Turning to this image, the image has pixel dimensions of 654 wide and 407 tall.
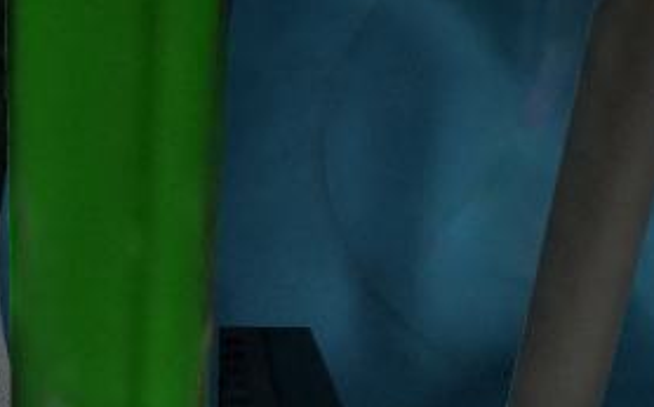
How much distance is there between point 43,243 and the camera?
133 mm

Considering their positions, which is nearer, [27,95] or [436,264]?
[27,95]

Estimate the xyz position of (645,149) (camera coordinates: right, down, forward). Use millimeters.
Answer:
(27, -5, 131)

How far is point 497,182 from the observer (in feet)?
0.68

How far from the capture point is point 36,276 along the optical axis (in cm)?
13.5

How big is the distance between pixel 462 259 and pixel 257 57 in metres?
0.04

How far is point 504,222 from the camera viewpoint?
0.691 feet

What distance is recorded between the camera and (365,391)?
0.21 m

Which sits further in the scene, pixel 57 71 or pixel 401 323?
pixel 401 323

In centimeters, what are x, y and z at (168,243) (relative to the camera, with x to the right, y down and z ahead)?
(-1.4, 0.3, 12.8)

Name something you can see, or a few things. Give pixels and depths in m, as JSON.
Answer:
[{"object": "green plastic spatula", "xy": [81, 19], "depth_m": 0.123}]

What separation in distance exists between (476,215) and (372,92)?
2.3 cm

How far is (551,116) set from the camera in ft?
0.66

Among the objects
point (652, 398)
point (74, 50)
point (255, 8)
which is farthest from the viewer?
point (652, 398)

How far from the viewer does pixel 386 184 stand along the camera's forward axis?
21.4 centimetres

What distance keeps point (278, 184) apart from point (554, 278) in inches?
3.02

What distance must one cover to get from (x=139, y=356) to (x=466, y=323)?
0.306 feet

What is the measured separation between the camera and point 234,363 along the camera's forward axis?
0.435ft
